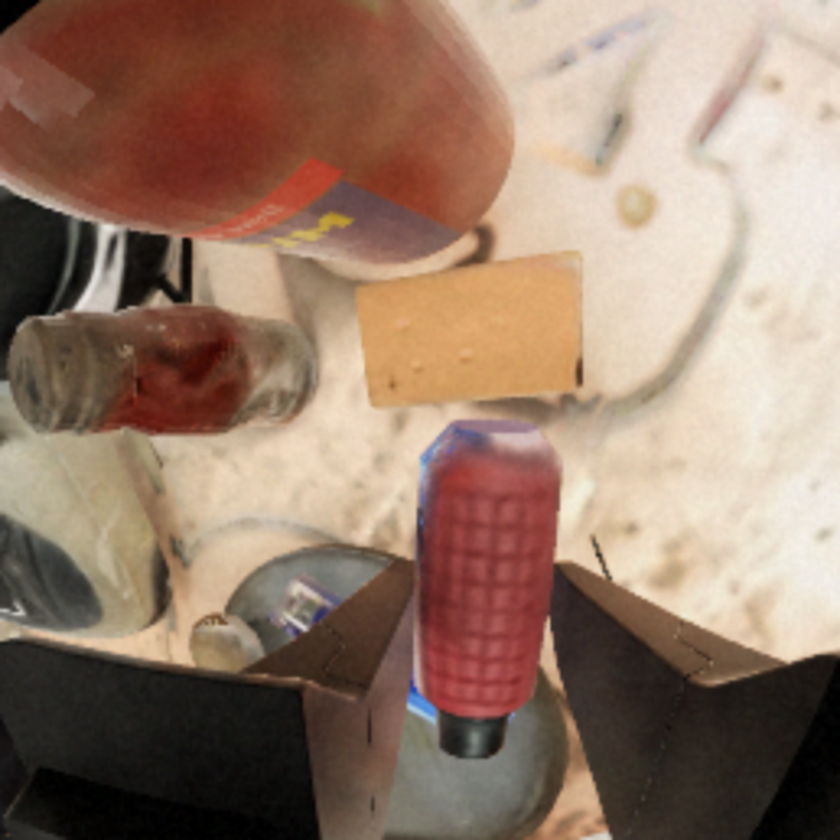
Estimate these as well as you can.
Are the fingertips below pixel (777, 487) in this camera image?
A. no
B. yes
B
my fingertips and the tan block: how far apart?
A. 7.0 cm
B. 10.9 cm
A
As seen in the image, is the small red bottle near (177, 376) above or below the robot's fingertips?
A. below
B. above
B
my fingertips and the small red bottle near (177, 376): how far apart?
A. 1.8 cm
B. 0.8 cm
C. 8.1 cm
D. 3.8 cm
C
